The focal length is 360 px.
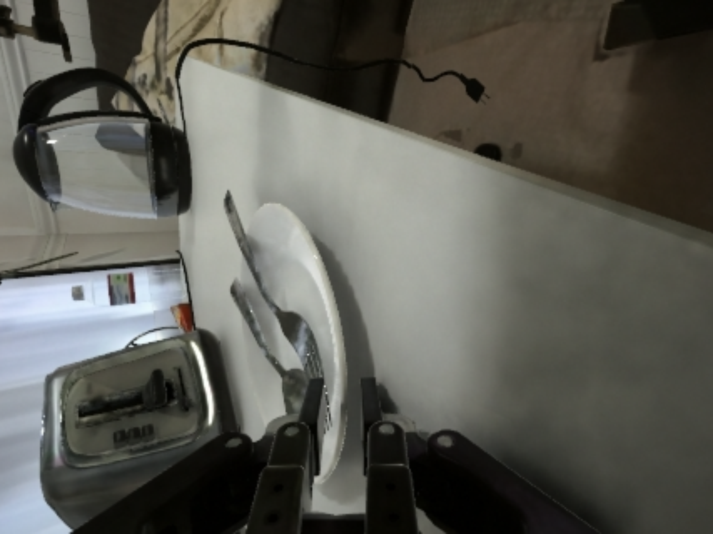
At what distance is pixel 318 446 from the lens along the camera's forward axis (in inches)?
5.22

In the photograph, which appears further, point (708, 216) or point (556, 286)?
point (708, 216)

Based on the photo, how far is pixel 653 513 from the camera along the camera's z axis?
80 mm

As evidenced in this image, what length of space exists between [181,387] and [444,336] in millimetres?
398

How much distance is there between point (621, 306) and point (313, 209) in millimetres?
161

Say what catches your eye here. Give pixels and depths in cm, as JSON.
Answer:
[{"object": "clear water bottle", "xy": [147, 284], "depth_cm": 71.6}, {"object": "silver spoon", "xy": [289, 386], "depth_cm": 24.1}, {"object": "black glass kettle", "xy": [59, 151], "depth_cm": 49.4}, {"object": "silver fork", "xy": [298, 327], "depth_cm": 22.7}]

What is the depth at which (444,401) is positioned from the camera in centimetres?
13.2

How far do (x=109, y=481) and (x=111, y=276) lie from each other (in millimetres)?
453

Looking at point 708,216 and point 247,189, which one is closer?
point 247,189

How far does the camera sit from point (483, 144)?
0.958 meters

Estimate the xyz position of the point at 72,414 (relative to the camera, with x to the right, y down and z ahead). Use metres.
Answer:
(-0.296, 0.154, 0.375)

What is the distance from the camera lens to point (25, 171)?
19.48 inches

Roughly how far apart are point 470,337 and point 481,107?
1.023 m

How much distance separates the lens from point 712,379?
0.070 meters

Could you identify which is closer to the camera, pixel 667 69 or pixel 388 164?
pixel 388 164

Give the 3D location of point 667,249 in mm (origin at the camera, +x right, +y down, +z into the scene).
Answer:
(63, -4, 74)

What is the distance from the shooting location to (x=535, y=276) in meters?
0.098

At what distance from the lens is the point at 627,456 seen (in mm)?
83
